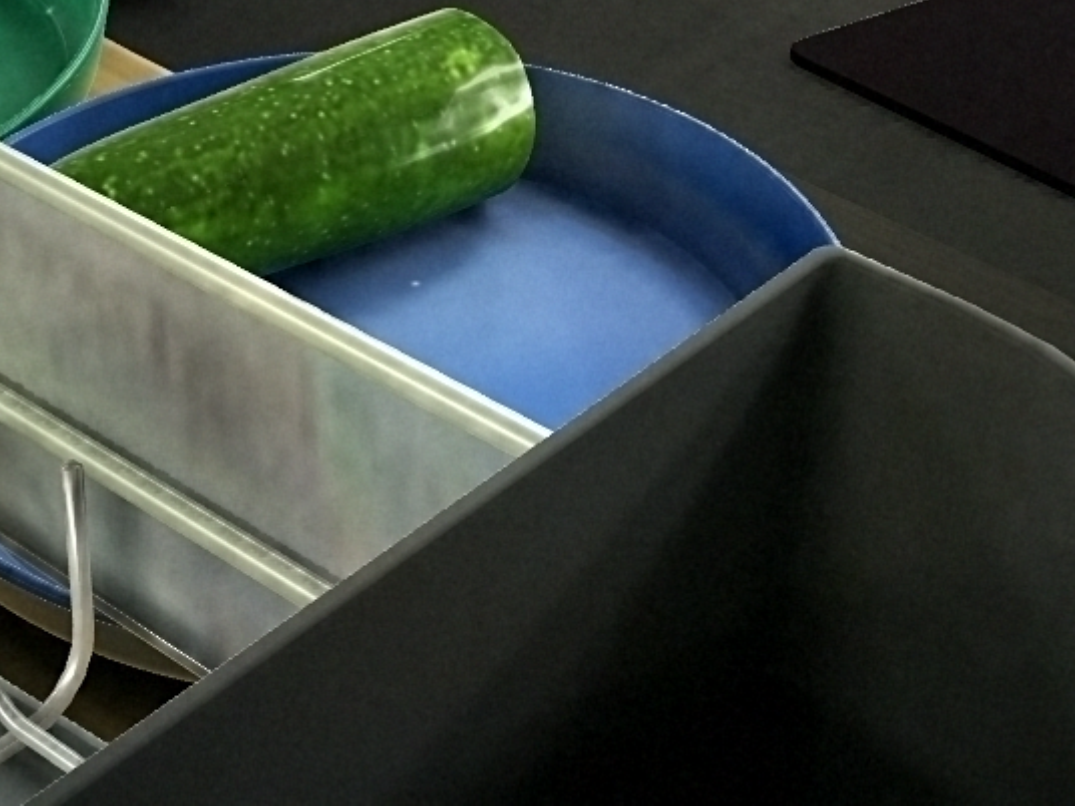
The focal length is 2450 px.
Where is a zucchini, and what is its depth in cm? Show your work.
Pixel: (307, 163)
Edges: (269, 72), (337, 252)
Span in pixels = √((337 - 269)² + (252 - 72)²) = 192 px
True span ≈ 3.8 cm
Depth = focal length × true span / span in pixels = 2450 × 3.8 / 192 = 48.5 cm
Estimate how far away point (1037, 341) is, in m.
0.207
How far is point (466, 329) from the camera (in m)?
0.482
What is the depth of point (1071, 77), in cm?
209.0
